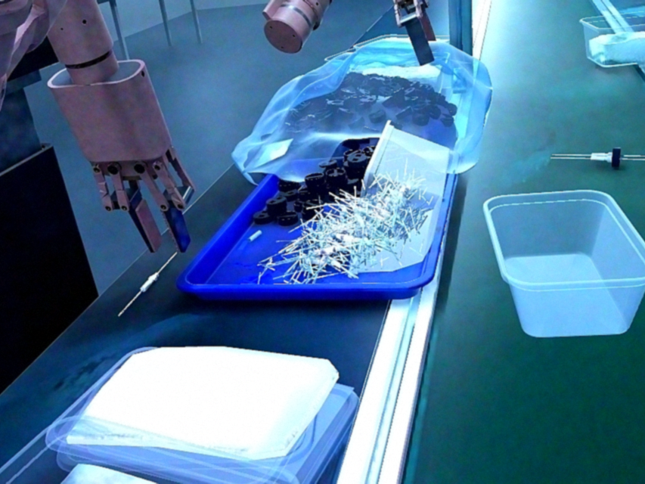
Query: Find the depth of the clear tub at 597,271. No need to be exact.
Result: 67 centimetres
Query: At what distance from the camera does the point at 122,84 appear? No need to be exact.
Result: 57 centimetres
Query: distance camera the point at 182,296
No need to be exact.
Result: 72 centimetres
Query: When you look at this photo, can you tell me which of the two, the point at 565,401 or the point at 341,156, is positioned farther away from the camera that took it?
Result: the point at 341,156
Query: From where this photo was taken, how far away is the point at 507,327? No need to be exact.
Result: 61 centimetres
Query: Compare the point at 477,434 with the point at 364,40: which one is closer to the camera?
Result: the point at 477,434
